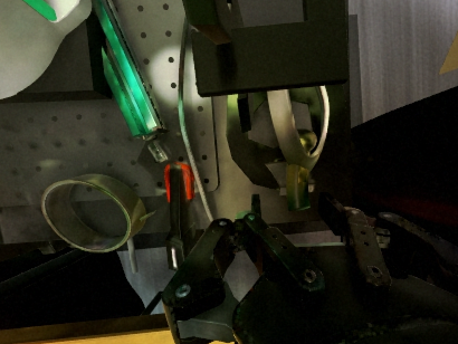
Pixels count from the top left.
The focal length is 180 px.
**Question:** Which sits nearest the claw tips: pixel (120, 200) or pixel (270, 181)?
A. pixel (270, 181)
B. pixel (120, 200)
**Answer:** A

**Question:** Could you tell me the side and height adjustment to line the gripper up with pixel (17, 175)?
A. 0.285 m to the right, then 0.016 m up
B. 0.285 m to the left, then 0.016 m up
**Answer:** B

**Question:** How much distance separates the camera from pixel (17, 175)?
A. 0.341 m
B. 0.190 m
C. 1.097 m
D. 0.612 m
**Answer:** B

